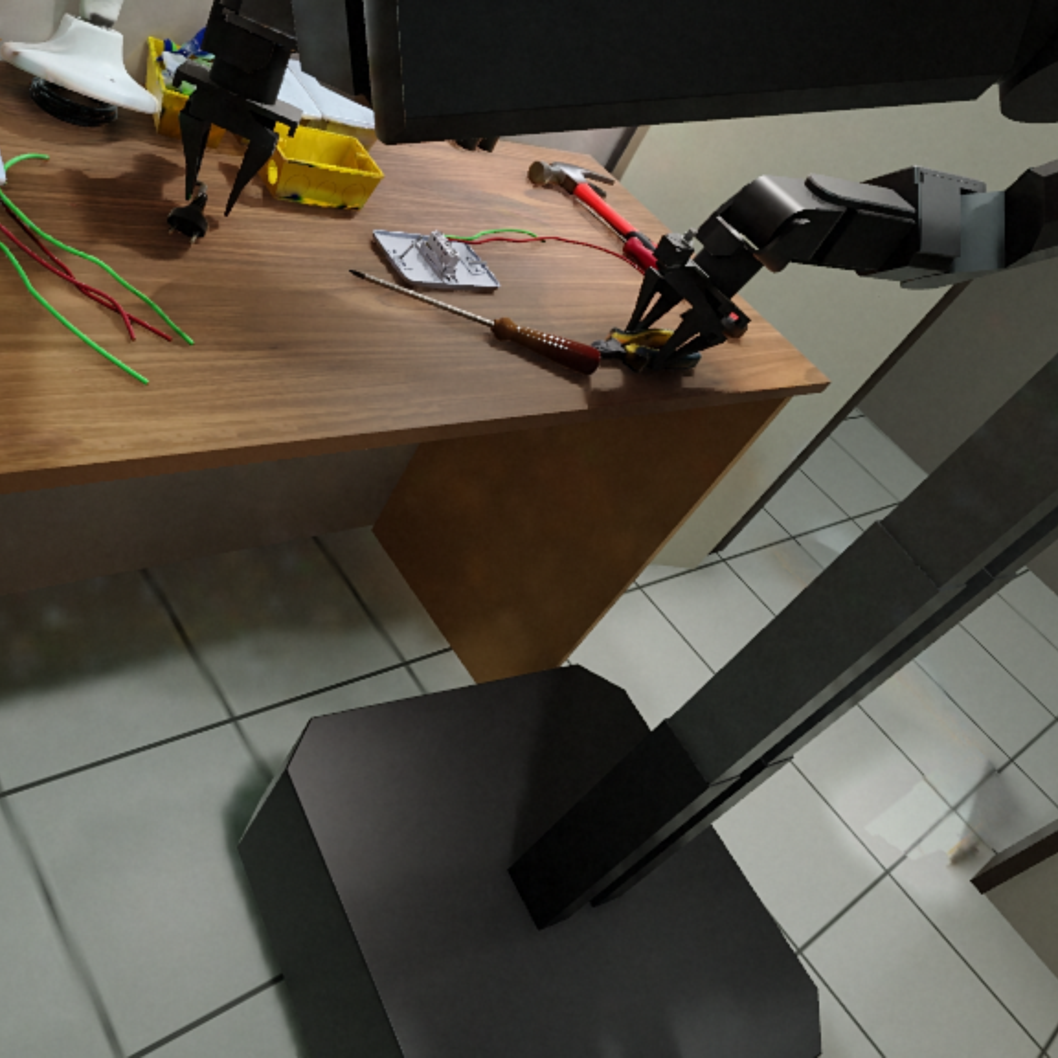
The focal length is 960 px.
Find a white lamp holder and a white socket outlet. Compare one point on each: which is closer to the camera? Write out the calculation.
White lamp holder: pixel (72, 65), depth ≈ 81.9 cm
White socket outlet: pixel (430, 261), depth ≈ 95.0 cm
Depths: 81.9 < 95.0
Closer: white lamp holder
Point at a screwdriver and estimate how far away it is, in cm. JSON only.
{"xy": [579, 362], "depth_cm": 91.6}
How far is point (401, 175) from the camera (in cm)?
108.4
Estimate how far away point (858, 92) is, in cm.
51.5
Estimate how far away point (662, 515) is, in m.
1.392
